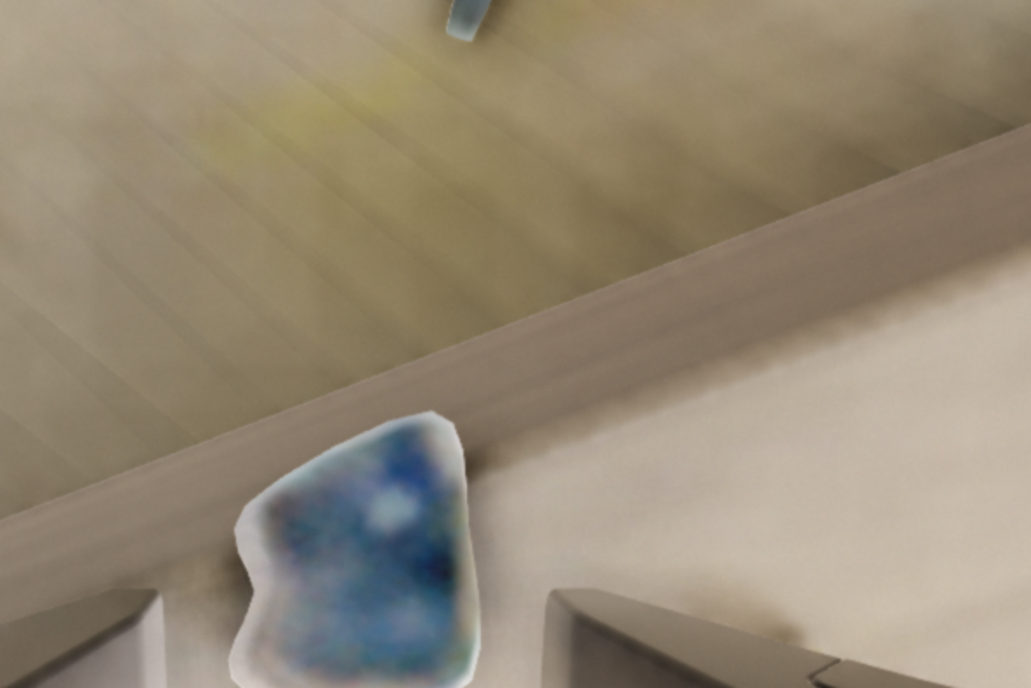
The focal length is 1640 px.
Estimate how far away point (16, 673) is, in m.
0.092
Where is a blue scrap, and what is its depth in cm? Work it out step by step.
Location: (375, 631)
Edges: (252, 582), (473, 558)
Apparent size = √((473 - 252)² + (582 - 558)²) = 222 px
Real size ≈ 1.8 cm
Depth = focal length × real size / apparent size = 1640 × 1.8 / 222 = 13.3 cm
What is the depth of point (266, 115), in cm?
15.0
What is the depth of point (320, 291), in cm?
15.7
